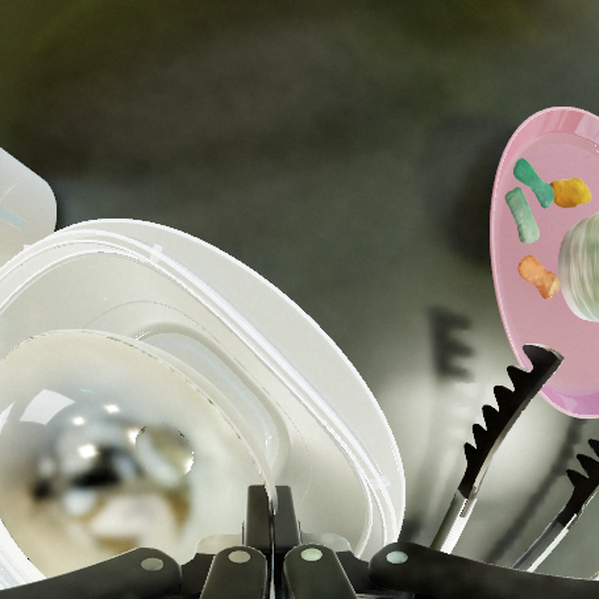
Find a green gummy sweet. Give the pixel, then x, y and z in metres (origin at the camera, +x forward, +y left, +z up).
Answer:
[544, 188], at (0.169, -0.144, 0.058)

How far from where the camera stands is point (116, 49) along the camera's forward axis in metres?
0.174

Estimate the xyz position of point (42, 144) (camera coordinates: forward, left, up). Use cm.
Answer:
(17.1, 16.1, 9.5)

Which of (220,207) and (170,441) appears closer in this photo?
(170,441)

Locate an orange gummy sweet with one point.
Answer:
(579, 194)

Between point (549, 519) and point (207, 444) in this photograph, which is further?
point (549, 519)

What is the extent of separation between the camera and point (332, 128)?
17.6 cm

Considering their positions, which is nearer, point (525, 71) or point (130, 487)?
point (130, 487)

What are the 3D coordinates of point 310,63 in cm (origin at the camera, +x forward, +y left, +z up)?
(17.6, -0.9, 13.4)

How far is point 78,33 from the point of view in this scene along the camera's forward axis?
17.3cm

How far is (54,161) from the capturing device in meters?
0.171

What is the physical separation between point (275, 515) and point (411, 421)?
104 mm

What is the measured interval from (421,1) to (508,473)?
0.307 metres

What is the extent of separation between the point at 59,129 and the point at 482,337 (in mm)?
276

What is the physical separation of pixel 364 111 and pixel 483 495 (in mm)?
229

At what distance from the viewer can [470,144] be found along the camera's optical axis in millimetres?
178

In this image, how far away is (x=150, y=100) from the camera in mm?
173

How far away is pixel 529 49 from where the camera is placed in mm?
182

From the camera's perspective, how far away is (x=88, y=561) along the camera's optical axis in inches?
4.50
